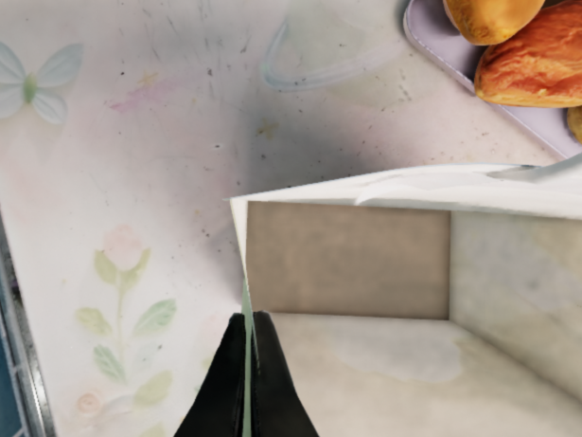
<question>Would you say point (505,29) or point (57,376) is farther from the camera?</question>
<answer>point (57,376)</answer>
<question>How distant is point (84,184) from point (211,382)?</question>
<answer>32.3 cm</answer>
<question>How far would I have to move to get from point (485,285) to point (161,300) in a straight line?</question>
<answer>30.1 cm</answer>
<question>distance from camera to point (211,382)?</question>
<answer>7.2 cm</answer>
